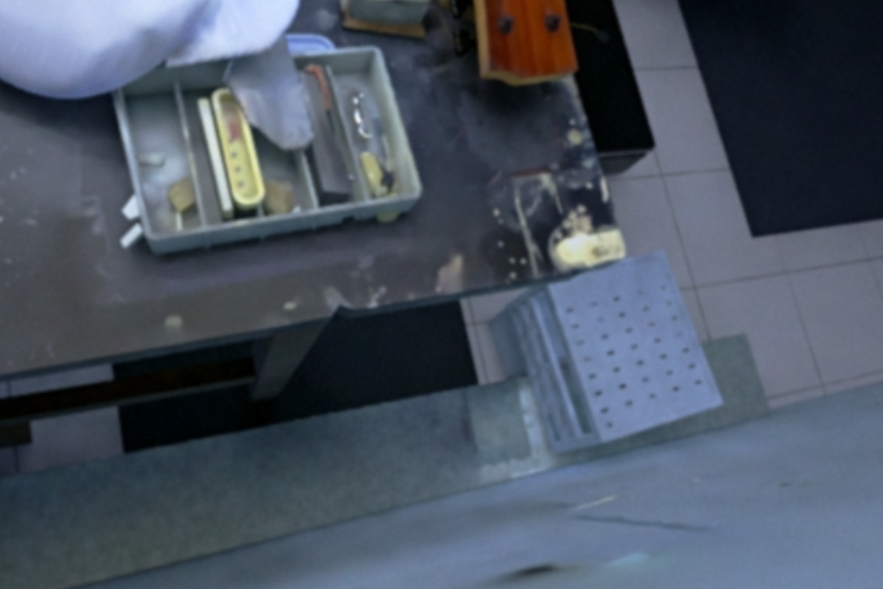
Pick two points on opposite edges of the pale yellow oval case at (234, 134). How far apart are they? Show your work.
Physical size ≈ 8.3 cm
Edge pixels: (223, 88), (252, 207)
Size in the image = √((252 - 223)² + (207 - 88)²) = 122 px
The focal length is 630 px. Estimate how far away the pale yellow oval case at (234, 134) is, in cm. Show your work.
Distance from the camera = focal length · physical size / size in the image = 630 · 8.3 / 122 = 42.9 cm
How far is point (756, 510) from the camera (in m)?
0.542
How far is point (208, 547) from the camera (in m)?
1.021
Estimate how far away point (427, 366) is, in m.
1.313
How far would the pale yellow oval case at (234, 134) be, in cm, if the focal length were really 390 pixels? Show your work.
Distance from the camera = focal length · physical size / size in the image = 390 · 8.3 / 122 = 26.5 cm
